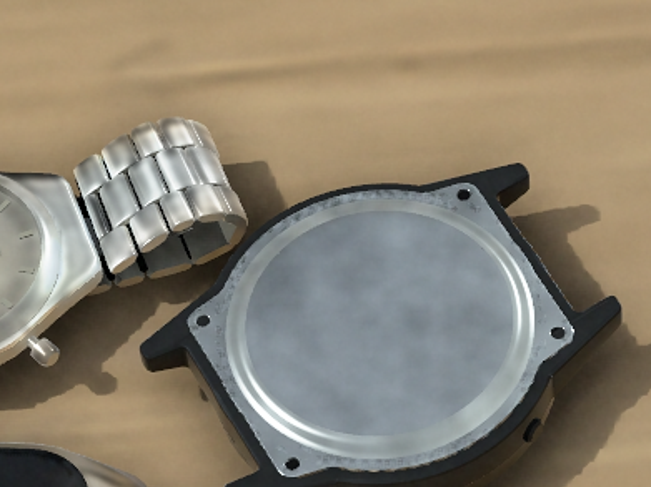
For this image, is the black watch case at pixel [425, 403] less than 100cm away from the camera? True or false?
true
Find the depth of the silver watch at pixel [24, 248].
59.1cm
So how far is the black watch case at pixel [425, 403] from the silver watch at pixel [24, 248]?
6.2cm
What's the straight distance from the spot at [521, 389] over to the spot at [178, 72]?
8.2cm
